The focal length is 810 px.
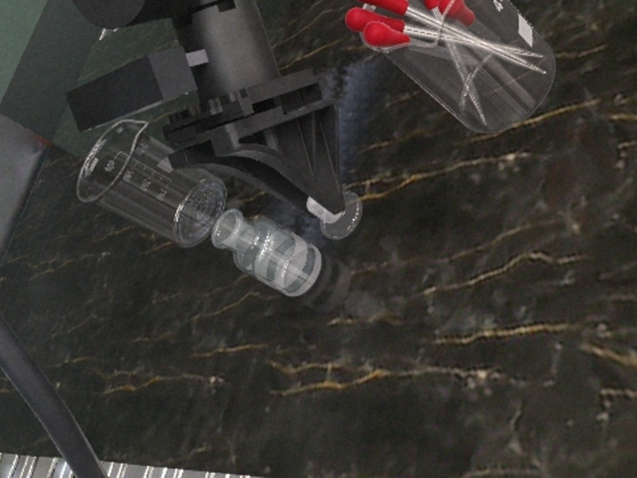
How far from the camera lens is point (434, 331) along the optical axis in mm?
515

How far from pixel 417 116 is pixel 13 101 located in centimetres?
120.6

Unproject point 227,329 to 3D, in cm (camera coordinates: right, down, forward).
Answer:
(-7.5, 7.5, 67.0)

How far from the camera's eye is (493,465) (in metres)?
0.445

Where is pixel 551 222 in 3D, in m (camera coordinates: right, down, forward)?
(0.140, -0.010, 0.488)

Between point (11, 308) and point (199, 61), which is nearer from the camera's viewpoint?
point (199, 61)

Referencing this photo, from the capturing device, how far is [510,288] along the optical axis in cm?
48.8

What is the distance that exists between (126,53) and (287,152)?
0.648 metres

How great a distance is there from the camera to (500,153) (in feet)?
1.776

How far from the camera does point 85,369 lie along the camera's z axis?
80.8cm

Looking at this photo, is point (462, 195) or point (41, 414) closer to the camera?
point (41, 414)

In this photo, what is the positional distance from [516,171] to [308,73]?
150mm

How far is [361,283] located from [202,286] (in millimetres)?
198

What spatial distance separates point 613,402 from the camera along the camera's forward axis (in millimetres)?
413

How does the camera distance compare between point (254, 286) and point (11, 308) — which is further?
point (11, 308)

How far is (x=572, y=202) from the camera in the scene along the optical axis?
1.587 ft

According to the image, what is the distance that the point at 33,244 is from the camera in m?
1.044
